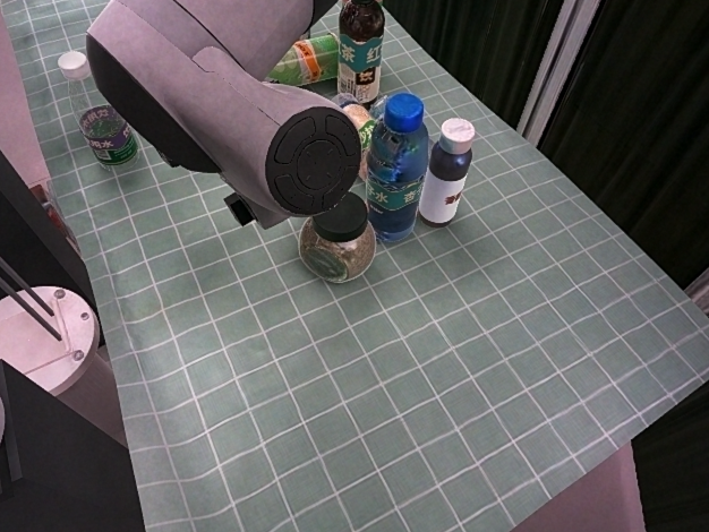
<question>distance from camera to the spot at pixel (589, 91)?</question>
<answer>Approx. 1007 millimetres</answer>
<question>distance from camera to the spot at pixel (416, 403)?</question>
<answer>Approx. 568 millimetres</answer>
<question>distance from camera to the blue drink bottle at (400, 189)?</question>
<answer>Approx. 590 millimetres</answer>
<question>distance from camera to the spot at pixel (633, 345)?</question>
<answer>Approx. 614 millimetres</answer>
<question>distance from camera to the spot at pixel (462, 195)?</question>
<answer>Approx. 729 millimetres</answer>
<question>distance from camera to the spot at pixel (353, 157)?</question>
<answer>Approx. 336 millimetres</answer>
